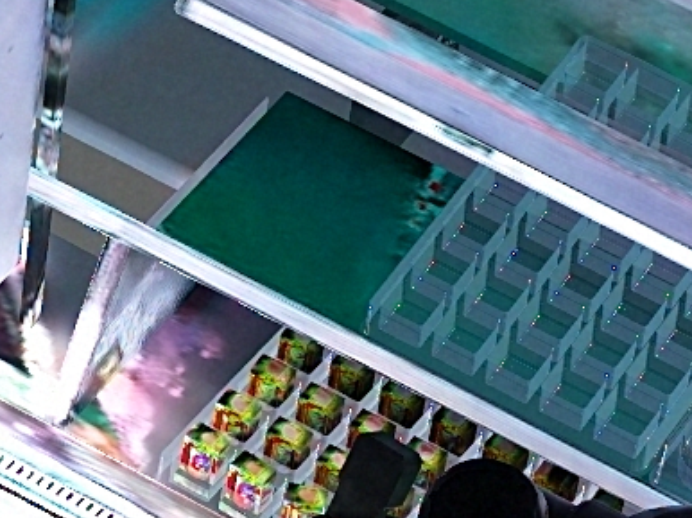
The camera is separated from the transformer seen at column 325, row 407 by 4.14 m.
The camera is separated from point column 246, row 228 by 4.09 m.
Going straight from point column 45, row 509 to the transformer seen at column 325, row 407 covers 0.33 m.
